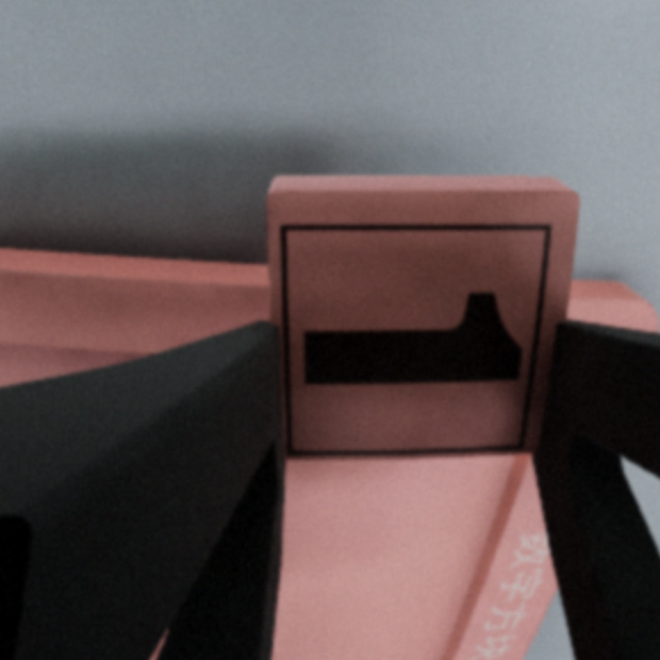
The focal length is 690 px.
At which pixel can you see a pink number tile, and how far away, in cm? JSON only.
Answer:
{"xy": [403, 292], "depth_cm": 6.7}

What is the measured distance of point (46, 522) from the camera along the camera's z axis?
1.6cm

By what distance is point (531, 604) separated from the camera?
0.177 metres

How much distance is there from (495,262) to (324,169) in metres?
0.063

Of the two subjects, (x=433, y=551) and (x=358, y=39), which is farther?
(x=433, y=551)

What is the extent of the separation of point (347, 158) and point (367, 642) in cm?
13.2

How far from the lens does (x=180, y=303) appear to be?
0.385 feet

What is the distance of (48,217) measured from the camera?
0.383 ft

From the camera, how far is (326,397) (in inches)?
2.82

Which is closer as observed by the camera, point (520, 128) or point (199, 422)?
point (199, 422)

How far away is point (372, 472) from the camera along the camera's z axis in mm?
151

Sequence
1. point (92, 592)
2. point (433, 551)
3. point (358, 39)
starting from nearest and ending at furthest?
1. point (92, 592)
2. point (358, 39)
3. point (433, 551)

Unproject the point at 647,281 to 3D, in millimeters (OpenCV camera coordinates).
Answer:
(73, -10, 147)

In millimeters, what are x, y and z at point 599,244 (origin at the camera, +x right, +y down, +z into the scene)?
(58, -17, 140)

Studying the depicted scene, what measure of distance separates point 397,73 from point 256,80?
0.083ft

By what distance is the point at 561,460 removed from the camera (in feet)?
0.220

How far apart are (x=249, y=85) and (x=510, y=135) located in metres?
0.051

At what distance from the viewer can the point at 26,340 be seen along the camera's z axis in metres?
0.115
